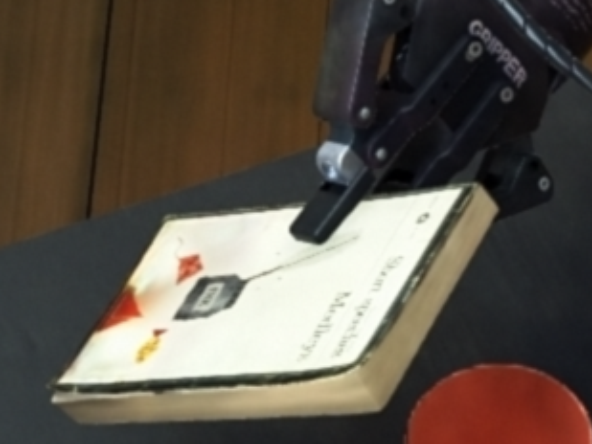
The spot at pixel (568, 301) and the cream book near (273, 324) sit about 0.22 metres from each other.
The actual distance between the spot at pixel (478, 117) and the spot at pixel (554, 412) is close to 0.12 metres.
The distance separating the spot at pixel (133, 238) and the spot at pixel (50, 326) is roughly 0.06 metres.
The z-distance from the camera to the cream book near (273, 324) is 1.85 metres.
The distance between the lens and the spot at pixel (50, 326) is 2.03 metres.
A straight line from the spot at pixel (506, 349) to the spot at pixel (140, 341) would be 0.19 metres long.
